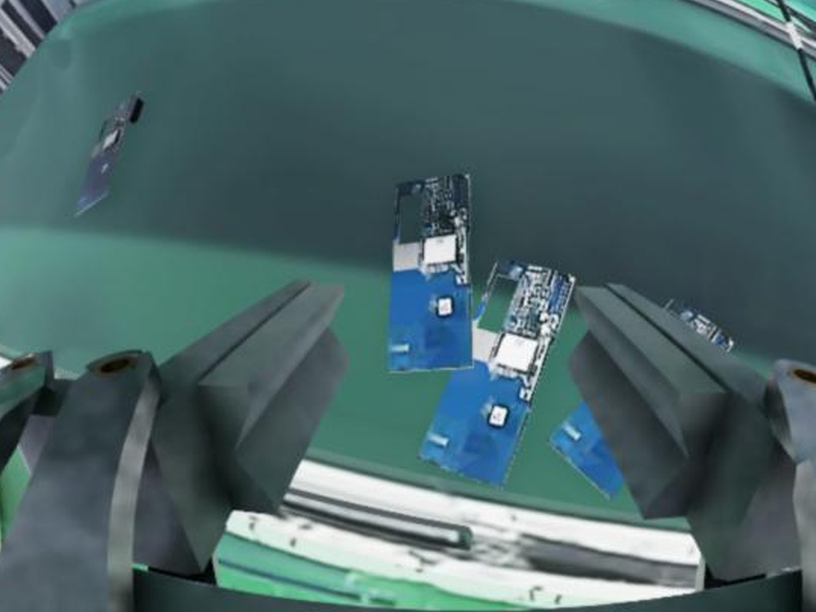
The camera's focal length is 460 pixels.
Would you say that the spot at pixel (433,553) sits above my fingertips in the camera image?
No.
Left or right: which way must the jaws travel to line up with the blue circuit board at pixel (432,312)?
Confirmed: left.
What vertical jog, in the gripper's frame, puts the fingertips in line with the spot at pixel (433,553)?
Move 104mm down.
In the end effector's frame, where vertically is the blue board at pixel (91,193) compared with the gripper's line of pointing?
Nudge it 49mm up.
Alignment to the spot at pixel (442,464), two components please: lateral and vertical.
5mm left and 74mm down in the gripper's own frame.
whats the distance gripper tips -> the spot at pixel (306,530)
119mm, roughly.
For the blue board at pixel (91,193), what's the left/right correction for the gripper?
From here, 235mm left.
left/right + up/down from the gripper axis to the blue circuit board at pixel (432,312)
To center the blue circuit board at pixel (432,312) on the tool axis, the gripper moves 10mm left and 23mm down.
